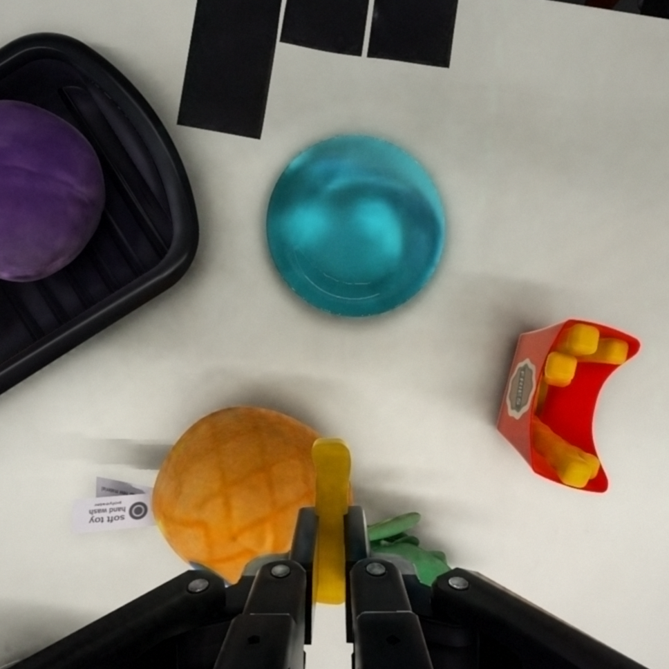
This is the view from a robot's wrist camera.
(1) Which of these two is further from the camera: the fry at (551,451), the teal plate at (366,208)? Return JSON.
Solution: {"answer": "teal plate"}
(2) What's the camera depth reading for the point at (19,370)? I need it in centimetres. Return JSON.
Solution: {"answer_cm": 24.6}
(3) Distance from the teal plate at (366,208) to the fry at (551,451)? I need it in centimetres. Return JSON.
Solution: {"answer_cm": 16.4}
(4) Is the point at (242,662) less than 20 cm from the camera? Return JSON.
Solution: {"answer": true}
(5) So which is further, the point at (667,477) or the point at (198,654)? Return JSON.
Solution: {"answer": "point at (667,477)"}
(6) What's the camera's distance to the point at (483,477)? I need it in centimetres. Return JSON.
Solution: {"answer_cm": 28.3}
